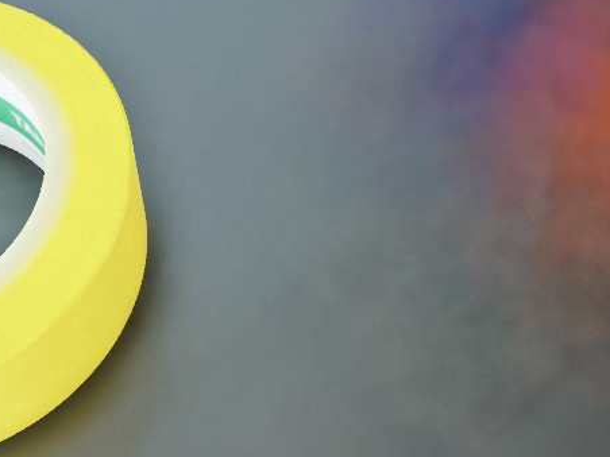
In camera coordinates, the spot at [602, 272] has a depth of 25.0 centimetres.
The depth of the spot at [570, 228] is 25.6 centimetres.
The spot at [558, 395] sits 23.1 centimetres from the camera.
